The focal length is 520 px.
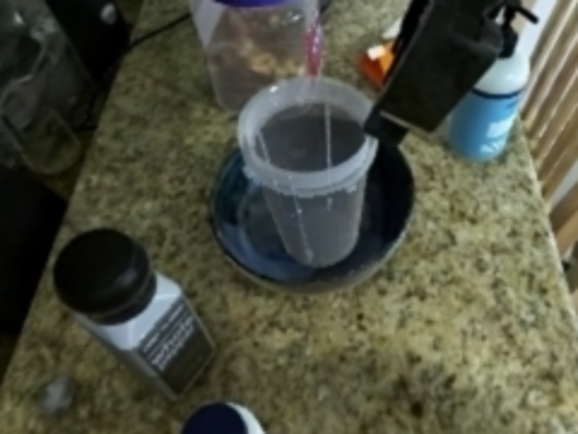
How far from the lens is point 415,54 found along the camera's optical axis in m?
0.176

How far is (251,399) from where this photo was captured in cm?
45.0

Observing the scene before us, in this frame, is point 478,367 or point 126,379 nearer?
point 478,367

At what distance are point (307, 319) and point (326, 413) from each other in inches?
3.21

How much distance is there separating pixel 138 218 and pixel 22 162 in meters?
0.294

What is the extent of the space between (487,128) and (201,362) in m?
0.345

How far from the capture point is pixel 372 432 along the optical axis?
1.387 ft

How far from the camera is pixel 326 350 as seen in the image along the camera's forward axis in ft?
1.518

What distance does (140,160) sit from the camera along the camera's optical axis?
0.602 m

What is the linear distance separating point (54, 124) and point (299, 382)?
0.479 m

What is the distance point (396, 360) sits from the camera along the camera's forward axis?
45.0 centimetres

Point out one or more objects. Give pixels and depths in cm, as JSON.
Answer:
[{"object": "clear plastic cup", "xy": [319, 167], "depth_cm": 49.3}]

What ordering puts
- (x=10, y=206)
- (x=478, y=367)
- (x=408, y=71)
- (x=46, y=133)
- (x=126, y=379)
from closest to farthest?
(x=408, y=71), (x=478, y=367), (x=126, y=379), (x=10, y=206), (x=46, y=133)

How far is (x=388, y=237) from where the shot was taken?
1.598ft

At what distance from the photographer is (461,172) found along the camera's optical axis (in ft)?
1.798

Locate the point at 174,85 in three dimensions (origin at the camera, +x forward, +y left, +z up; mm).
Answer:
(663, 132, 161)

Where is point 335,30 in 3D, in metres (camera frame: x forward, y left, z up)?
(0.698, -0.068, 0.255)

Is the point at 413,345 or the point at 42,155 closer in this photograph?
the point at 413,345
